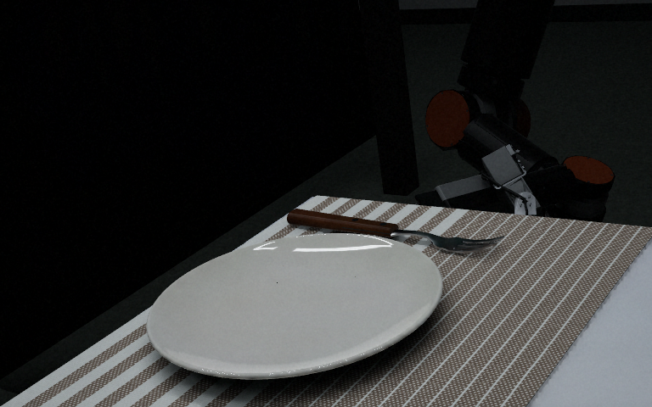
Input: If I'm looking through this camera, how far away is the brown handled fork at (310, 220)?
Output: Maybe 80 centimetres.
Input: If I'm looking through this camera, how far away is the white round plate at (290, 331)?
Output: Maybe 64 centimetres.
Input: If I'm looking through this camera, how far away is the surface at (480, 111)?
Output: Maybe 138 centimetres.
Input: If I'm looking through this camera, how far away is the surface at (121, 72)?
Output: Maybe 199 centimetres.
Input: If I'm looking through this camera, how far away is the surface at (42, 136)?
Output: Maybe 183 centimetres.
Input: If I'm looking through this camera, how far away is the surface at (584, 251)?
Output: Maybe 69 centimetres.
